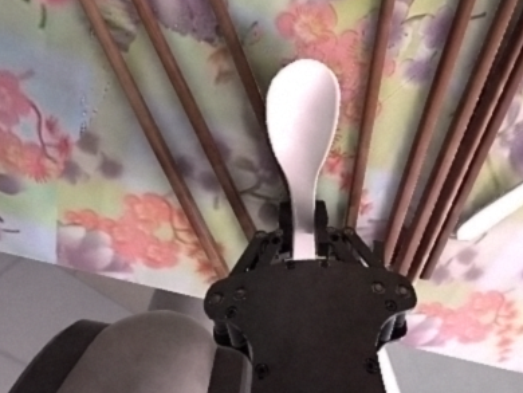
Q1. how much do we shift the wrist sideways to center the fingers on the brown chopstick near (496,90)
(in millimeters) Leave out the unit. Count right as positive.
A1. +106

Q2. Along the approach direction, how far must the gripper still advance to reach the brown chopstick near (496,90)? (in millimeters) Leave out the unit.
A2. 6

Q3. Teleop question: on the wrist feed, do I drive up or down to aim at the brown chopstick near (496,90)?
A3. up

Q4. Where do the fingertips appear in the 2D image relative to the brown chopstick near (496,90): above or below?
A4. below

